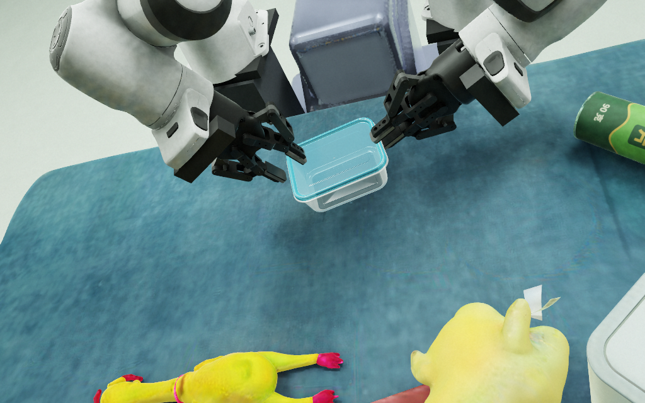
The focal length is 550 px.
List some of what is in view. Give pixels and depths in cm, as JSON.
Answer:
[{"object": "green can", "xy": [615, 133], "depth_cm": 66.6}, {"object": "clear plastic container", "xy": [365, 186], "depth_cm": 78.1}, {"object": "yellow plush toy", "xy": [472, 347], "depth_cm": 52.2}, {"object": "teal lid", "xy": [325, 156], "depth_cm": 80.5}]

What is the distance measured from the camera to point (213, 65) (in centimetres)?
107.5

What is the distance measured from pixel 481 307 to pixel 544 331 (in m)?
0.065

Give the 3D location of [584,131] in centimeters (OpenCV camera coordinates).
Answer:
(33.1, -8.8, 69.7)

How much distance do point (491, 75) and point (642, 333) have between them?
0.341 m

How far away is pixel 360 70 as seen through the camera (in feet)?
3.634

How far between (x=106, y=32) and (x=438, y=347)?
0.481 m

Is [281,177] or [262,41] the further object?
[262,41]

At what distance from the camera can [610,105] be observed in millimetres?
676

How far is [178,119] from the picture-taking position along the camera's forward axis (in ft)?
2.107

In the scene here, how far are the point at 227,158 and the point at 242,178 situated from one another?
0.044 metres

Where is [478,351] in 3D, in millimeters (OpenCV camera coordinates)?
(146, 141, 518)

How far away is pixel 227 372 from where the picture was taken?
640 millimetres

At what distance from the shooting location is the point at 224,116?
68.9cm

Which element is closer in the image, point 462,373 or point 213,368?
point 462,373

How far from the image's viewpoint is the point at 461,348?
52.5cm

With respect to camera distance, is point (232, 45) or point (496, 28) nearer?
point (496, 28)

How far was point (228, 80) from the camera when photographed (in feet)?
3.623
